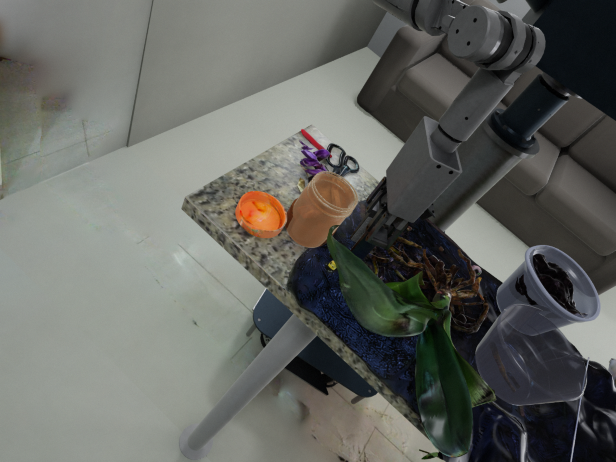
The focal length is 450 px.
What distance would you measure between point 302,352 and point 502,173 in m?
0.87

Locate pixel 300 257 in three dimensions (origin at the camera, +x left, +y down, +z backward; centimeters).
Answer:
(1.2, 4.0, -67.8)

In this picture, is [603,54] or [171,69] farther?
[171,69]

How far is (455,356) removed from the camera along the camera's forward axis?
57.4 centimetres

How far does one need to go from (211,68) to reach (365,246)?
1.81 meters

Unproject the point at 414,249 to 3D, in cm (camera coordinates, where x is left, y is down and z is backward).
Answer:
(-18.9, 3.3, -80.0)

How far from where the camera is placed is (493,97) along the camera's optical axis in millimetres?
474

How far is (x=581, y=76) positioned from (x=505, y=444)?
2.304 feet

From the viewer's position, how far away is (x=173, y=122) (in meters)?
2.25

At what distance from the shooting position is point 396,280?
0.74m

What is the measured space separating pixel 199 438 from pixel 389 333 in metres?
0.97

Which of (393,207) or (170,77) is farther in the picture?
(170,77)

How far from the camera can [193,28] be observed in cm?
185.0

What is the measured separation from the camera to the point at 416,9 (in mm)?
485

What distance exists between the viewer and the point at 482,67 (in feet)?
1.44

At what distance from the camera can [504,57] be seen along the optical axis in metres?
0.42

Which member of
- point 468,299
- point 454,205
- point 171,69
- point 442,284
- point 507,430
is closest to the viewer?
point 507,430
